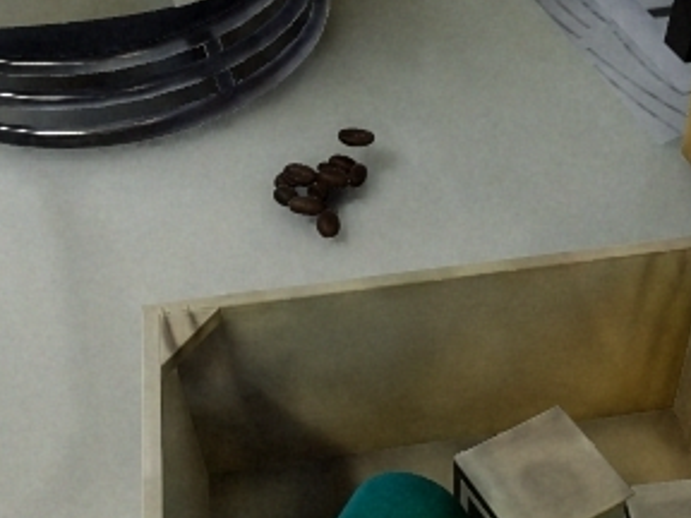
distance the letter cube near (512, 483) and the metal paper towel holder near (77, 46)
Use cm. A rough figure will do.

23 centimeters

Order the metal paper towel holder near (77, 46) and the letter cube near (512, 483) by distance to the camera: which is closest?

The letter cube

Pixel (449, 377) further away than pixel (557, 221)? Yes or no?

No

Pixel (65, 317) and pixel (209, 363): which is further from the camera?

Pixel (65, 317)

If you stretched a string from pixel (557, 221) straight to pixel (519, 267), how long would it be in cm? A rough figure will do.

11 centimeters

